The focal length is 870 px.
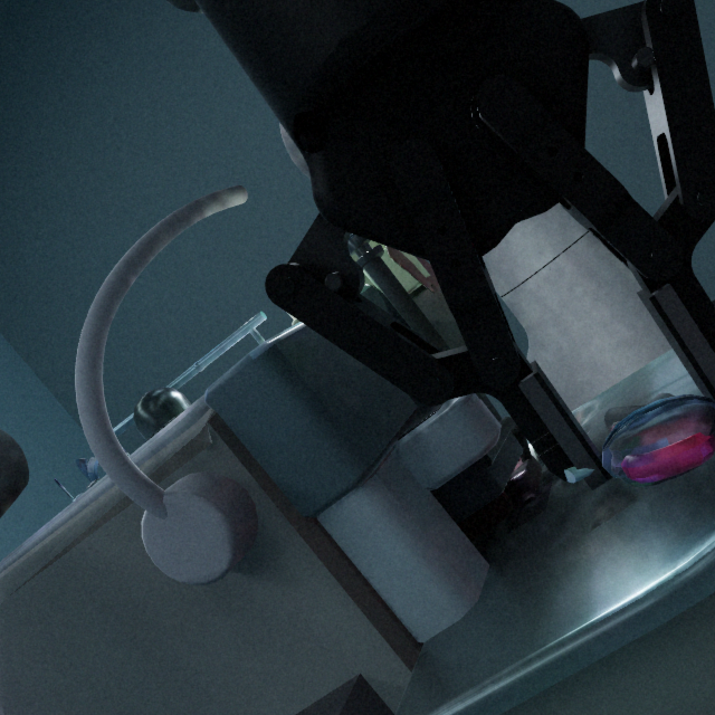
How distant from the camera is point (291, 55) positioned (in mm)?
213

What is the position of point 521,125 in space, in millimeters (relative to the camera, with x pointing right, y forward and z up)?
(41, 217, 58)

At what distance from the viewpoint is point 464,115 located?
22.7cm

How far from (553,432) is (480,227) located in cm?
5.9

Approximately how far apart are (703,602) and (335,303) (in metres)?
0.127

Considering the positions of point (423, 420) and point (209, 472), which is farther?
point (423, 420)

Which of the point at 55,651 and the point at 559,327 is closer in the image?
the point at 55,651

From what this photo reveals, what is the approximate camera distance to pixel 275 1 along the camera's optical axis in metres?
0.209

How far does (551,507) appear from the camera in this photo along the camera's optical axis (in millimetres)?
329

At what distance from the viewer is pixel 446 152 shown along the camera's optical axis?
22.9 cm

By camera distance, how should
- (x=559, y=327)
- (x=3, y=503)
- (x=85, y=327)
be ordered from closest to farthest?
(x=85, y=327)
(x=559, y=327)
(x=3, y=503)

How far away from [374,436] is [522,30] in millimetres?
143

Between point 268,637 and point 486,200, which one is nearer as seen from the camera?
point 486,200

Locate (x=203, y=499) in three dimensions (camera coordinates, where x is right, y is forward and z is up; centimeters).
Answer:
(-4.8, 27.8, -4.5)

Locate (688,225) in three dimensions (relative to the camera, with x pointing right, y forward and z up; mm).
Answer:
(87, 225, 35)

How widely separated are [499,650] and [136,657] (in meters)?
0.144

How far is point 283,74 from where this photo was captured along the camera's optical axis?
0.218 metres

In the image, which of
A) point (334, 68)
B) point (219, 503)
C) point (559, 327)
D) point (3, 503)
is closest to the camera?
point (334, 68)

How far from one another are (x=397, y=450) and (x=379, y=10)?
0.534 feet

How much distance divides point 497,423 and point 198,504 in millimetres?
111

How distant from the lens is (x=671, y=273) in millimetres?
222

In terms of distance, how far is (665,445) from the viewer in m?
0.208

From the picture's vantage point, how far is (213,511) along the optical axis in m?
0.277
